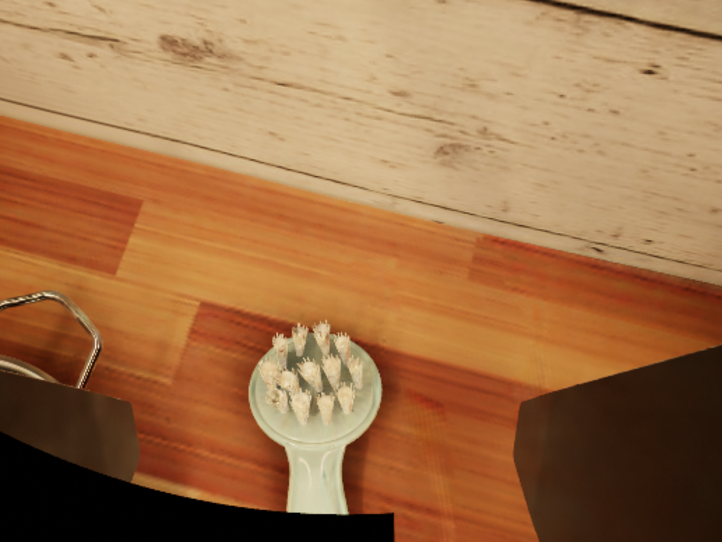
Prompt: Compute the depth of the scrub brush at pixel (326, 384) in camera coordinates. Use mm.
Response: 219 millimetres

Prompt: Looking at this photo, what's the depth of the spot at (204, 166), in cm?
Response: 25.5 centimetres

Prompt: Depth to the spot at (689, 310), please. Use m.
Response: 0.244 metres

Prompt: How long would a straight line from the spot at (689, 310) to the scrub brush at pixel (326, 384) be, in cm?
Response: 12.6 centimetres

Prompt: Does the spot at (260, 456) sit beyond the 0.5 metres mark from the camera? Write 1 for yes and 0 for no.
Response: 0

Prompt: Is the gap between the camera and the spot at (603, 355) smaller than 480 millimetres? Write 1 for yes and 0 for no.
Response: 1

